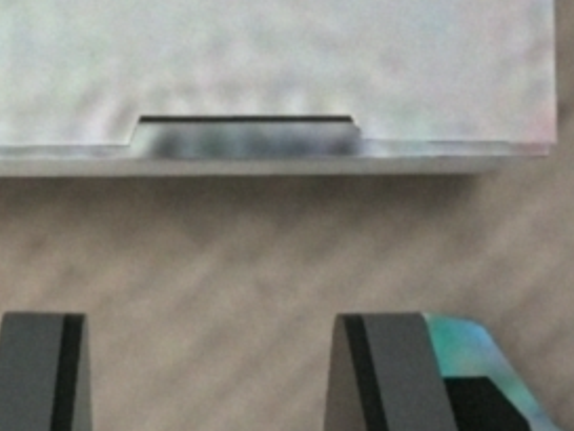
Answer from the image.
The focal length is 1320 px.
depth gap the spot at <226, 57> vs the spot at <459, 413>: 86 mm.
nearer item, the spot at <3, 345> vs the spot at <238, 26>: The spot at <3, 345>.
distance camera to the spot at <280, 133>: 195 mm.
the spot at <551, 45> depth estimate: 198 mm.
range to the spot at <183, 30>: 191 mm.
